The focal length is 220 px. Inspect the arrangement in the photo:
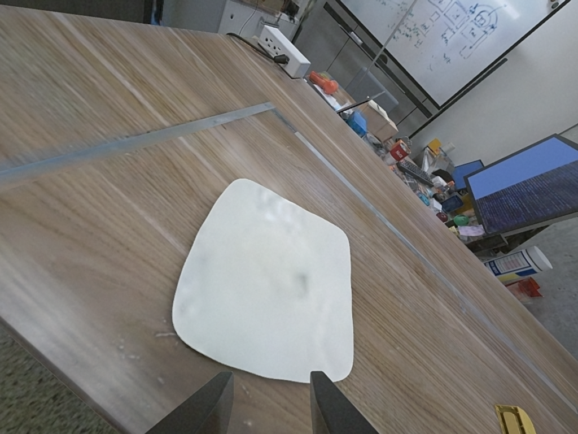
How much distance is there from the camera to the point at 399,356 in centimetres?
31.3

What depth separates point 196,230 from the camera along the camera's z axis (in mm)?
244

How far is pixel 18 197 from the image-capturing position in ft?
0.58

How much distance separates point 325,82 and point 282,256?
1.09 meters

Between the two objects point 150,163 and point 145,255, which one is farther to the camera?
point 150,163

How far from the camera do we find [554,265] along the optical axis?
3.381ft

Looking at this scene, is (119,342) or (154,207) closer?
(119,342)

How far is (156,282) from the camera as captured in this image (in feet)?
0.66

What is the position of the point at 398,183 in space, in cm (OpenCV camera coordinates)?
(32.8, -9.9, 65.2)

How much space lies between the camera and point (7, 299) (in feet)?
0.49

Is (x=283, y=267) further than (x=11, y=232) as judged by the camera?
Yes

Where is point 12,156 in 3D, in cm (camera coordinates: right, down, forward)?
(-24.0, -5.2, 18.9)

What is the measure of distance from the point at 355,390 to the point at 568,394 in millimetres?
736

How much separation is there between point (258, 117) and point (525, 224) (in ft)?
3.02

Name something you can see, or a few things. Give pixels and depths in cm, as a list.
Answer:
- white wipes canister (508, 268): 94.7 cm
- dark grey keyboard (412, 168): 117.9 cm
- white plate (251, 300): 23.3 cm
- orange toy (329, 89): 107.4 cm
- white power outlet box (277, 40): 57.7 cm

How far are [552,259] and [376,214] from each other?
49.01 inches

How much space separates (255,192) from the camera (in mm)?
294

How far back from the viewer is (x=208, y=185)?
0.28 m
